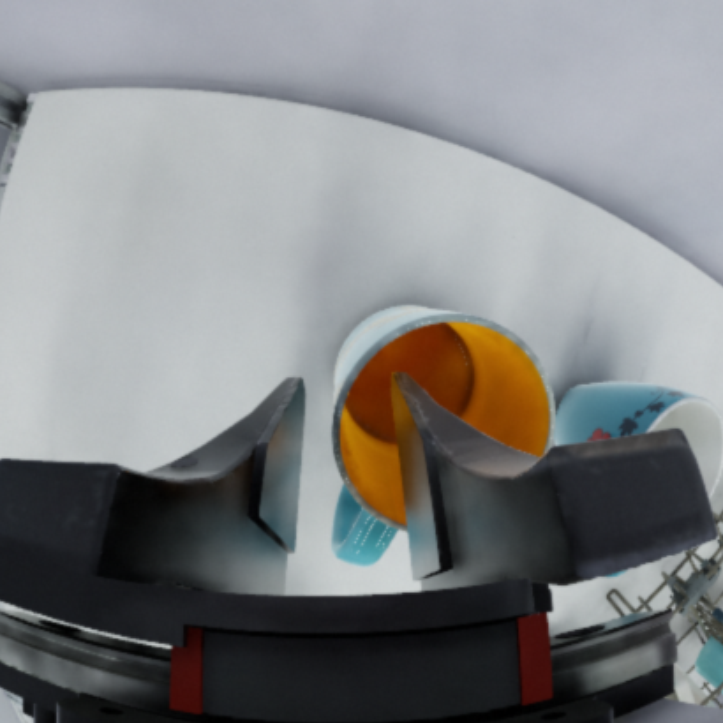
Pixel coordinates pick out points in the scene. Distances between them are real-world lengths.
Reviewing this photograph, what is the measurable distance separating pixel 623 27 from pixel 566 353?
0.207m

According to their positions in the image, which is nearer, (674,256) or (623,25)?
(623,25)

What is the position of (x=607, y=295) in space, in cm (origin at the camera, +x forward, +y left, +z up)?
(25.5, -17.6, 4.9)

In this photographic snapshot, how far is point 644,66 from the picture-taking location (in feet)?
0.357

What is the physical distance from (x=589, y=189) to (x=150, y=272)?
1.023ft

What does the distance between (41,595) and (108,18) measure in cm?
27.1

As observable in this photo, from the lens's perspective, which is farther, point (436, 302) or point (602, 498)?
point (436, 302)

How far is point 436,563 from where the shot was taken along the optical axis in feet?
0.250

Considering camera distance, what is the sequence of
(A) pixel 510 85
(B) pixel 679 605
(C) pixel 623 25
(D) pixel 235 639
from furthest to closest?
(B) pixel 679 605 > (A) pixel 510 85 > (C) pixel 623 25 > (D) pixel 235 639

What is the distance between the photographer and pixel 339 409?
0.140 meters

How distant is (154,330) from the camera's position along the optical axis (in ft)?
0.808

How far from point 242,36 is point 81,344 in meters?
0.229

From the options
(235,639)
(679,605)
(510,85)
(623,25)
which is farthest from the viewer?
(679,605)

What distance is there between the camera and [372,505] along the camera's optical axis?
148mm

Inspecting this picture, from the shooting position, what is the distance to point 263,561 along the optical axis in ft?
0.290

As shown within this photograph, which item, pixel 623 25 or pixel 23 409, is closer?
pixel 623 25

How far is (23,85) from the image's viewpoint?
0.693 feet

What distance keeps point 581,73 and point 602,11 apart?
44 millimetres

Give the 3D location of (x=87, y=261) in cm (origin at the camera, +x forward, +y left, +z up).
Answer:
(23.7, 19.1, 7.3)

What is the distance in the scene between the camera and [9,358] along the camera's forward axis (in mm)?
243

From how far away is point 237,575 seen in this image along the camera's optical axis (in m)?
0.068

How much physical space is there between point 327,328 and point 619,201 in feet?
0.767

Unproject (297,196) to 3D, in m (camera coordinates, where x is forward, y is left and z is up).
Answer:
(0.239, 0.039, 0.103)
